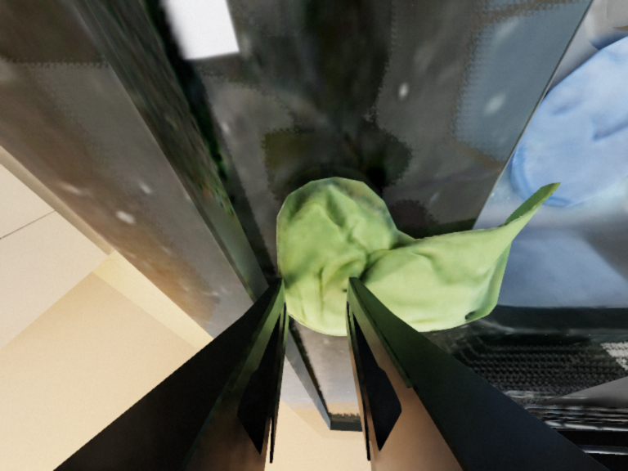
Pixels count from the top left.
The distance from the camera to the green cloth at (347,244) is 0.084 meters.
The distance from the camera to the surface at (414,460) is 0.040 meters.
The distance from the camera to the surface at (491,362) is 0.185 meters.
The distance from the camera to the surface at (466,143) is 0.061 meters.
